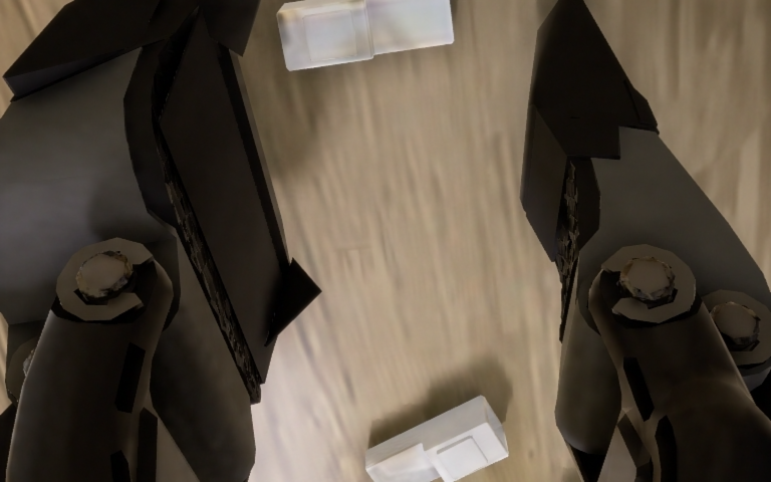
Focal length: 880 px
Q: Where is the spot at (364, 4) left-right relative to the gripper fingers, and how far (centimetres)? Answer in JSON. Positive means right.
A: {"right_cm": -0.5}
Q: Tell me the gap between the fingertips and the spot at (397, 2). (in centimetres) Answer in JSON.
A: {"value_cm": 0.9}
